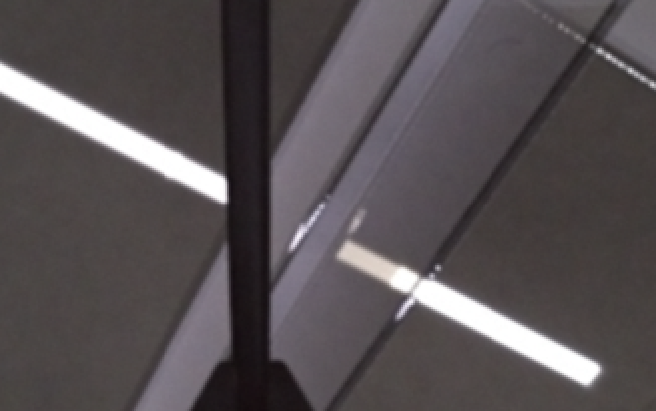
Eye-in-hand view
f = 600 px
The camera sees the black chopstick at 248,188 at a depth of eighty-eight millimetres.
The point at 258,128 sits eighty-five millimetres from the camera.
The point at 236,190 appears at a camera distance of eighty-eight millimetres.
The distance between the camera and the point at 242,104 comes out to eighty-four millimetres.
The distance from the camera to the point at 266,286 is ninety-four millimetres.
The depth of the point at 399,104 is one hundred ninety-eight millimetres.
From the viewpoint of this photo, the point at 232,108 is eighty-four millimetres away.
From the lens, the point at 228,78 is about eighty-three millimetres away.
